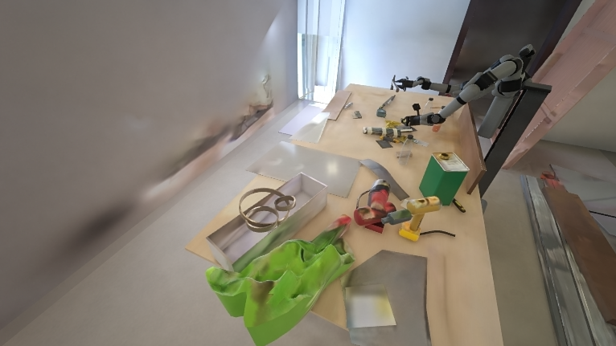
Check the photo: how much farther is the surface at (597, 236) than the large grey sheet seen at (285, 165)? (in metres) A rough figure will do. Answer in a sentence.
That's about 0.4 m.
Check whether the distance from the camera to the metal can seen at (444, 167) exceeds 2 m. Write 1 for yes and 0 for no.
0
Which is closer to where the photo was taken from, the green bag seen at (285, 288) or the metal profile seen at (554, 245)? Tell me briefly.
Should be the green bag.
